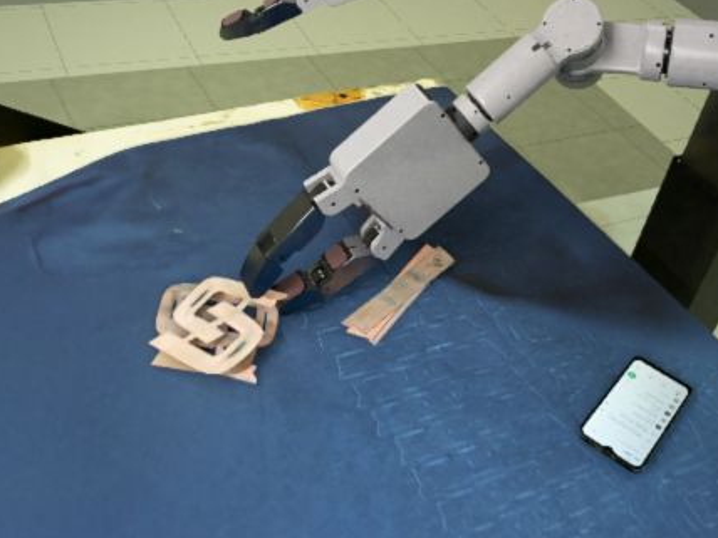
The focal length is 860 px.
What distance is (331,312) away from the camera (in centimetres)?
101.4

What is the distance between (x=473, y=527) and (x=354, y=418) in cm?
16.7

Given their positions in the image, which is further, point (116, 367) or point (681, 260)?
point (681, 260)

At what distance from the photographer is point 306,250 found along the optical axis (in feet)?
3.578

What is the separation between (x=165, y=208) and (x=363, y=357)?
0.343m

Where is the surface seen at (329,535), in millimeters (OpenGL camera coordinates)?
(-26, -244, -800)

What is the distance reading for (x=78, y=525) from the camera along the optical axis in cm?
78.2

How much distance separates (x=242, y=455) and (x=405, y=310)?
276 mm

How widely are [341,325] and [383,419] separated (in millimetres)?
139

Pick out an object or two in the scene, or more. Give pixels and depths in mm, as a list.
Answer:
- black smartphone [648,393]: 963 mm
- pale interlocked cutout [171,339]: 944 mm

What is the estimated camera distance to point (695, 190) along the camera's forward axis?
1.287 meters

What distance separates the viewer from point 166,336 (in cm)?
94.8

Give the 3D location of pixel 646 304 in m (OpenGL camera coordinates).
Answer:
(0.371, -0.046, -1.091)

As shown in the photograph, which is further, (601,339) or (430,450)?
(601,339)

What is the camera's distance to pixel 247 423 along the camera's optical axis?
883 mm

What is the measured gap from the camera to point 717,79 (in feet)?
2.916

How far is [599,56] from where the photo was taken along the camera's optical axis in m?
0.936

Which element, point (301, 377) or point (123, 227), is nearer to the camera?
point (301, 377)
